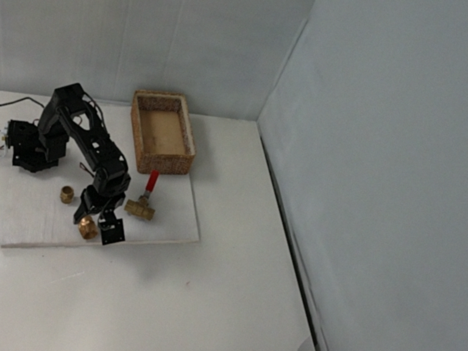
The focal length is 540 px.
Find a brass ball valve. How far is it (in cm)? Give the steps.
Position in the image: (149, 213)
Endpoints: (136, 216), (158, 171)
Size in pixels = √((158 − 136)² + (216 − 171)²) = 50 px
Physical size ≈ 10.2 cm
Distance from the camera = focal length × physical size ÷ size in pixels = 540 × 10.2 ÷ 50 = 110.2 cm
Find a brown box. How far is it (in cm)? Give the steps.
Position in the image: (174, 136)
Endpoints: (132, 135), (191, 129)
Size in pixels = √((191 − 132)² + (135 − 129)²) = 59 px
Physical size ≈ 13.8 cm
Distance from the camera = focal length × physical size ÷ size in pixels = 540 × 13.8 ÷ 59 = 126.3 cm
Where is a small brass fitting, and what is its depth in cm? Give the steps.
Position in the image: (65, 190)
Endpoints: (67, 186), (67, 204)
Size in pixels = 204 − 186 = 18 px
Physical size ≈ 3.7 cm
Distance from the camera = focal length × physical size ÷ size in pixels = 540 × 3.7 ÷ 18 = 111.0 cm
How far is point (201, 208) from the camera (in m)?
1.20
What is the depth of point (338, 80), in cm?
106.4
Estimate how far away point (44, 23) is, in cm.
112.8
